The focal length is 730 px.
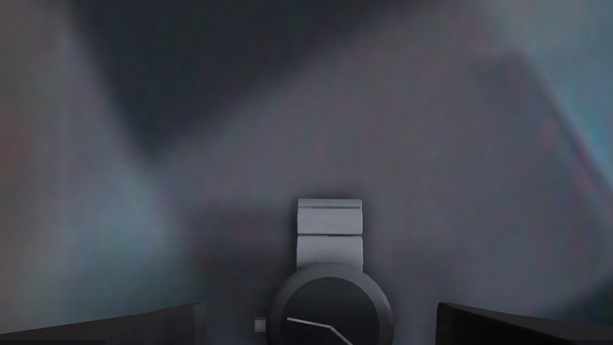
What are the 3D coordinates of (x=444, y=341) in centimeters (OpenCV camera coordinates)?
(3.0, 3.7, 16.0)

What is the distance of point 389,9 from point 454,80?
0.028 m

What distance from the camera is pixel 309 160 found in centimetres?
20.4

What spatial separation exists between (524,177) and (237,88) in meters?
0.084

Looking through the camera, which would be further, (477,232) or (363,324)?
(477,232)

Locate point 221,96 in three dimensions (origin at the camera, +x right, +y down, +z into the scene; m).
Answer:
(-0.024, -0.022, 0.208)

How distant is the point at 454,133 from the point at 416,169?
0.015 m

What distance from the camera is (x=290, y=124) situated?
0.206 meters

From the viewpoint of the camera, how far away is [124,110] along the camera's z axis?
0.207m

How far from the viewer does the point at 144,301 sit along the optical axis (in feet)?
0.653

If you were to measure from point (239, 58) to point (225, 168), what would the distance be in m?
0.032

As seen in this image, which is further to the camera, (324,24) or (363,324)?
(324,24)

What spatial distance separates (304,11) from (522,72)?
64mm

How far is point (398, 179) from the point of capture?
203mm

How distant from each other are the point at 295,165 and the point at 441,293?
53 mm

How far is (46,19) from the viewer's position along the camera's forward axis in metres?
0.211

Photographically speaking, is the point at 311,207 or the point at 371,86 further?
the point at 371,86

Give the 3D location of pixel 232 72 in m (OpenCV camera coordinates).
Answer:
(-0.021, -0.028, 0.208)

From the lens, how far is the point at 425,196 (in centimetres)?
20.2

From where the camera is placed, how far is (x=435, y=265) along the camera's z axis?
0.199 meters

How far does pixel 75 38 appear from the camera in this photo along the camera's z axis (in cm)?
21.1
